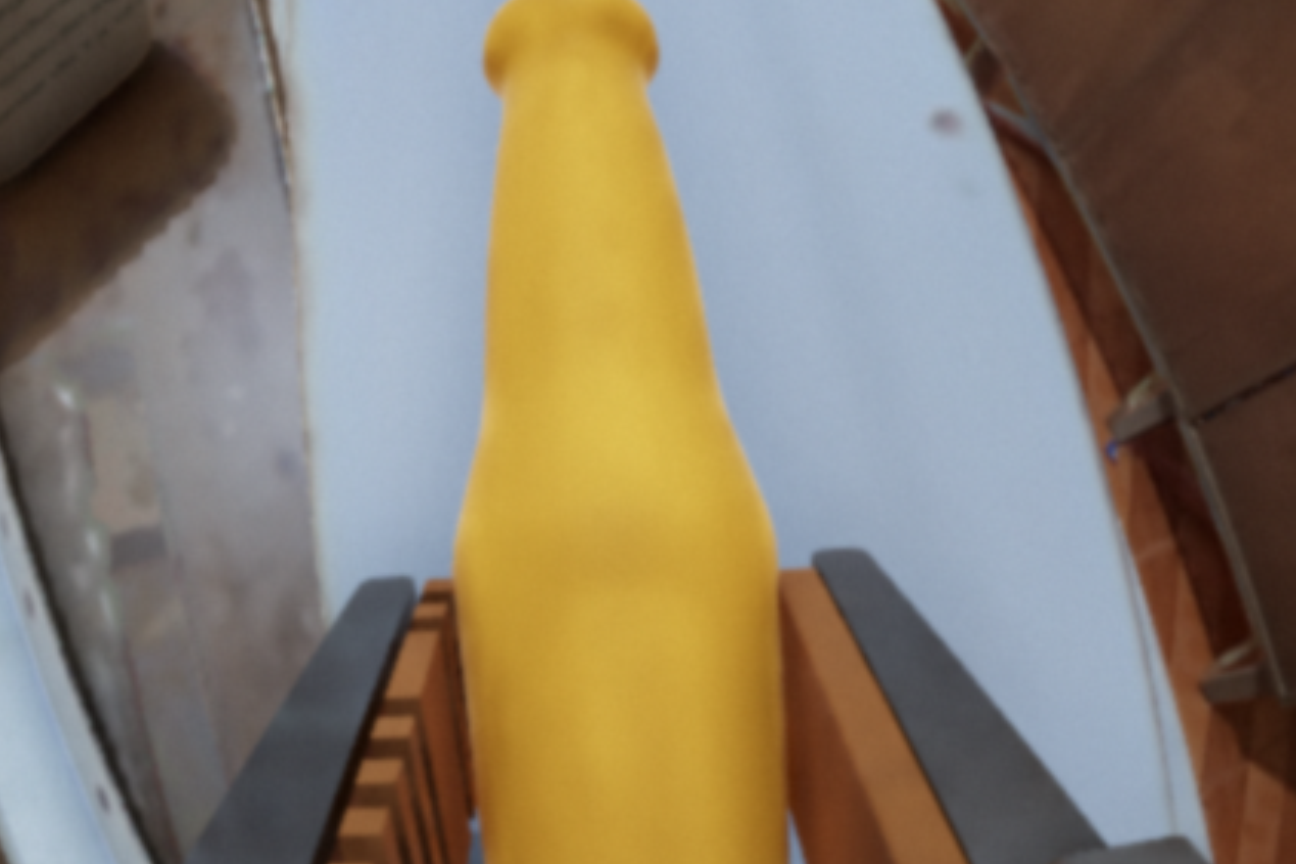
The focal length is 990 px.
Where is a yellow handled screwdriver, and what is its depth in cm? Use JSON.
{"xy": [611, 454], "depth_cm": 6.3}
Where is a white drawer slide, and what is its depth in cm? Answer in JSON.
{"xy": [44, 813], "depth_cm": 15.6}
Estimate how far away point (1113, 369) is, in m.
1.210
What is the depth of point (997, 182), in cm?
12.9
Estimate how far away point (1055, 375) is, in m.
0.123
